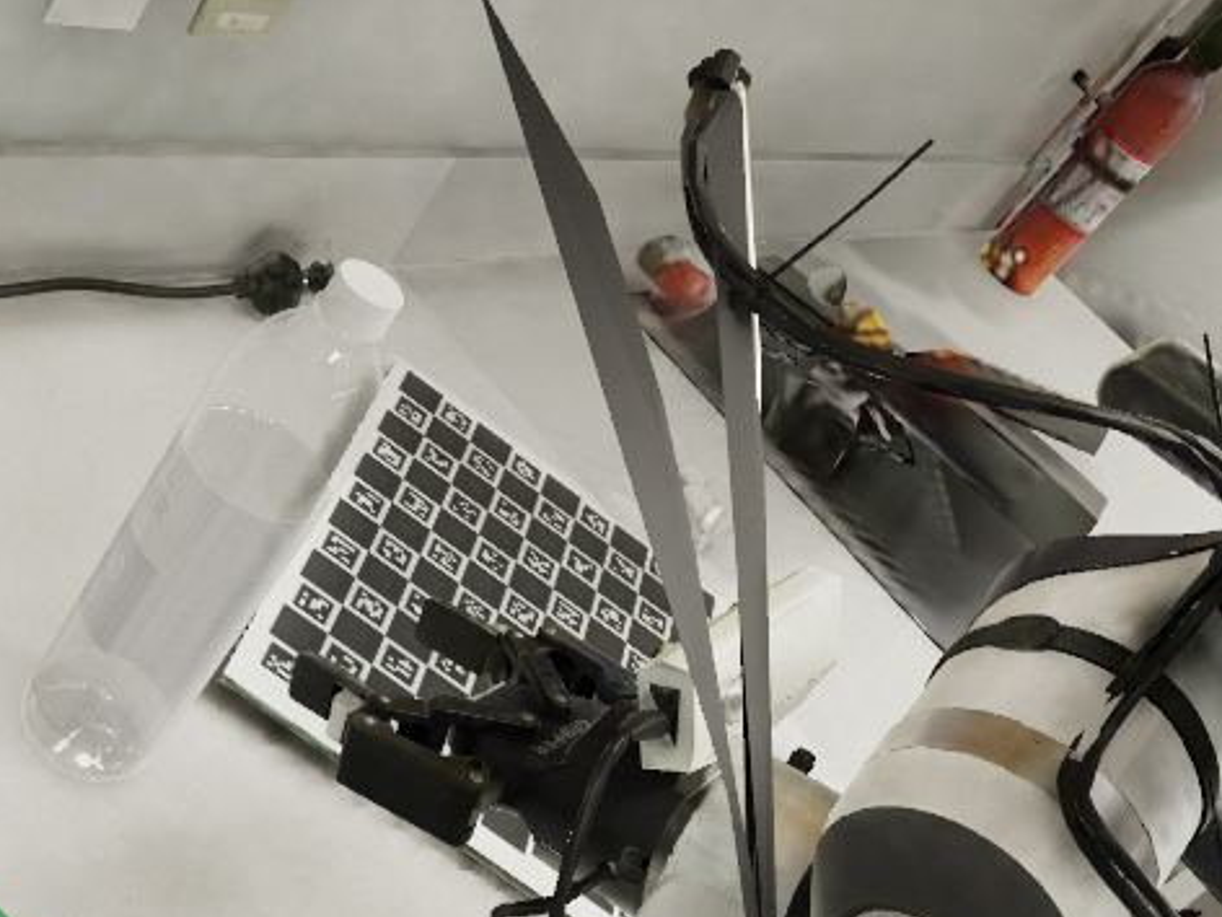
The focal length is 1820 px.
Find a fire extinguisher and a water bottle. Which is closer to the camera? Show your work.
Fire extinguisher: pixel (1023, 260), depth ≈ 212.5 cm
Water bottle: pixel (107, 687), depth ≈ 82.5 cm
Depths: 82.5 < 212.5
Answer: water bottle
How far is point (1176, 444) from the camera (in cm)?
51.8
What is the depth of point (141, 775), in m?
0.894
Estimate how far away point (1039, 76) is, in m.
2.015
